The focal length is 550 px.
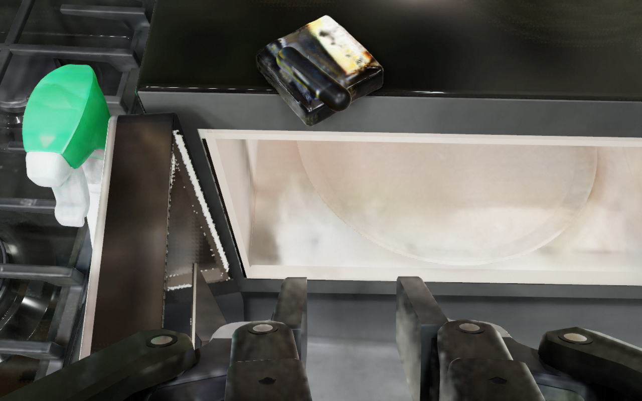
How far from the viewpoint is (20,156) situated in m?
0.569

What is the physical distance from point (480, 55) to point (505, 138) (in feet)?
0.160

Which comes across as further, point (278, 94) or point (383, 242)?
point (383, 242)

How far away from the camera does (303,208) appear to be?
51.0 cm

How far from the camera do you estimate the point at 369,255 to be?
489 millimetres

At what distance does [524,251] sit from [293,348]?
0.412m

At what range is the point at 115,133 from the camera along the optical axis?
246mm

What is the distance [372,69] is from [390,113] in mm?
30

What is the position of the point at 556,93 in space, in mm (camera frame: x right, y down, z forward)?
(111, -51, 259)

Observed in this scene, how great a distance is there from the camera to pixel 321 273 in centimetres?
47.6

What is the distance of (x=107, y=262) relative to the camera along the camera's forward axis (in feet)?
0.711

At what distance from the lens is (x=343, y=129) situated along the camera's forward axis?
28.3 cm

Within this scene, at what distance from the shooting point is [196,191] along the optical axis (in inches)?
11.78

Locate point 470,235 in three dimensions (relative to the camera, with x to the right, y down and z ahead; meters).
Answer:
(0.132, 0.031, 0.486)

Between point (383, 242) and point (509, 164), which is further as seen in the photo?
point (509, 164)

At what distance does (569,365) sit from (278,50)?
0.641ft

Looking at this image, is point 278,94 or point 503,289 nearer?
point 278,94
